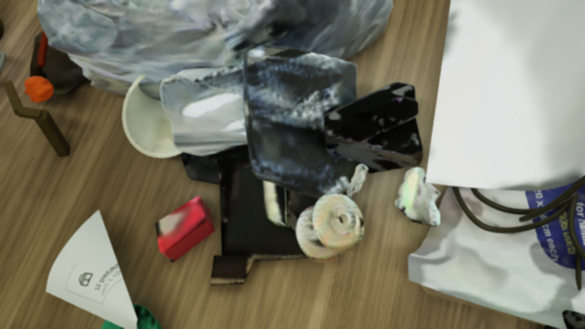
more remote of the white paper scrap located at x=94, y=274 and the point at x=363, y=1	point at x=363, y=1
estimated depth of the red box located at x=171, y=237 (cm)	57.8
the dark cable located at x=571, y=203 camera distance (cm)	57.2
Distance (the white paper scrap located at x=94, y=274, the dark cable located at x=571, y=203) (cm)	43.1
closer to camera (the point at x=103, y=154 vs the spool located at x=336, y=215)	spool located at x=336, y=215
